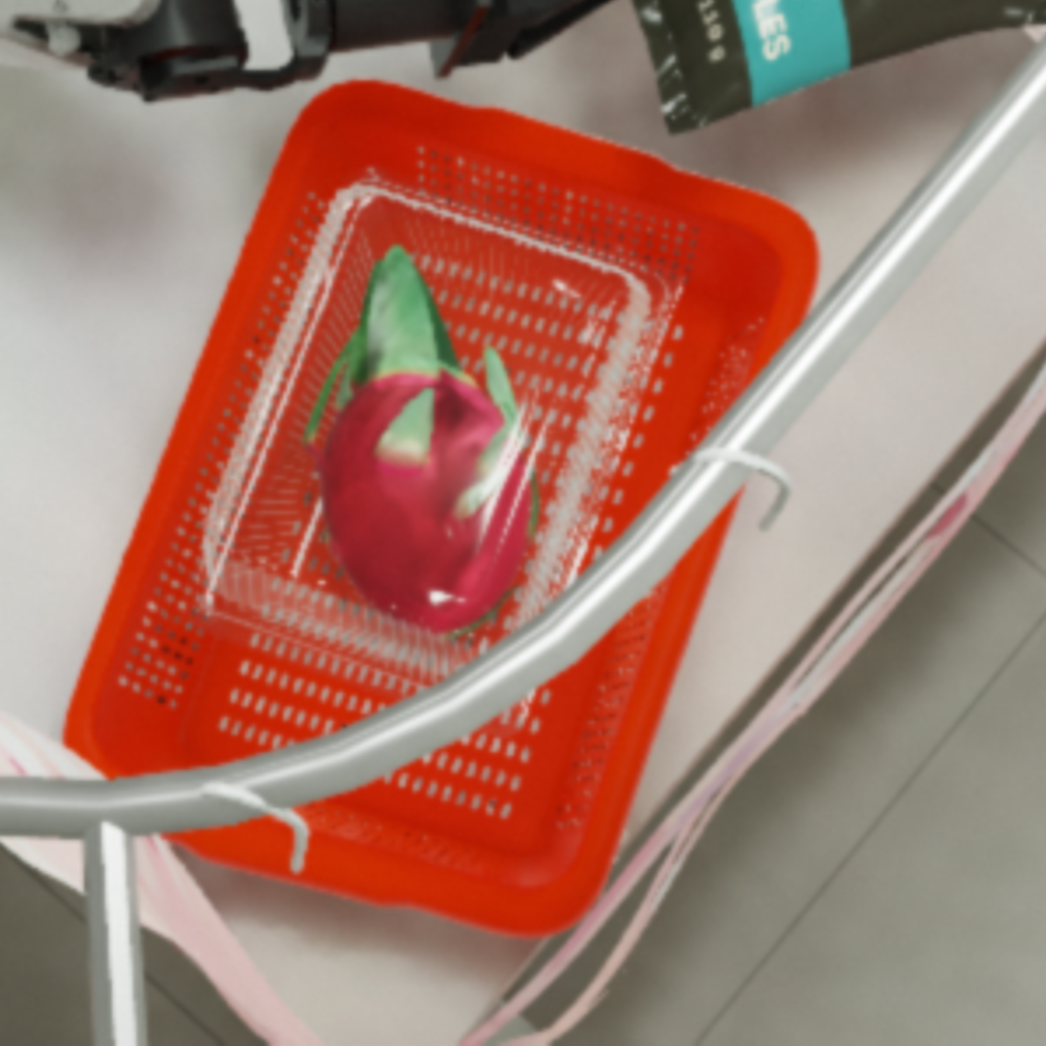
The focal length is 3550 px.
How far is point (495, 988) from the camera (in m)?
1.651
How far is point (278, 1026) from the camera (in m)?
1.372
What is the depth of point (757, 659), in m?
1.684
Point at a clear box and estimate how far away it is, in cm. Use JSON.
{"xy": [467, 425], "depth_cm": 160.9}
